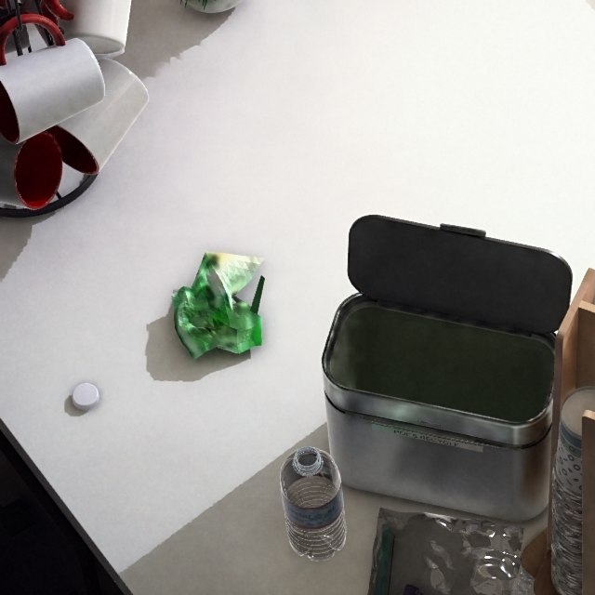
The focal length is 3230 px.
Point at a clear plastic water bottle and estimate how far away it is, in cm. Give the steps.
Position in the image: (304, 474)
Edges: (283, 507), (342, 499)
Size in the image = sqrt((342 - 283)**2 + (507 - 499)**2) = 60 px
True size ~ 6.2 cm
Distance from the camera = focal length * true size / size in the image = 3230 * 6.2 / 60 = 333.8 cm
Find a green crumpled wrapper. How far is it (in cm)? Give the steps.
Position in the image: (232, 323)
Edges: (173, 304), (258, 308)
Size in the image = sqrt((258 - 173)**2 + (308 - 304)**2) = 85 px
True size ~ 9.8 cm
Distance from the camera = focal length * true size / size in the image = 3230 * 9.8 / 85 = 372.4 cm
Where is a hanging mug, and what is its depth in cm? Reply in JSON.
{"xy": [38, 98], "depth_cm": 343.1}
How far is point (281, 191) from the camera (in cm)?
371.1
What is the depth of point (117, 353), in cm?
360.1
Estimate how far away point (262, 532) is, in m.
3.48
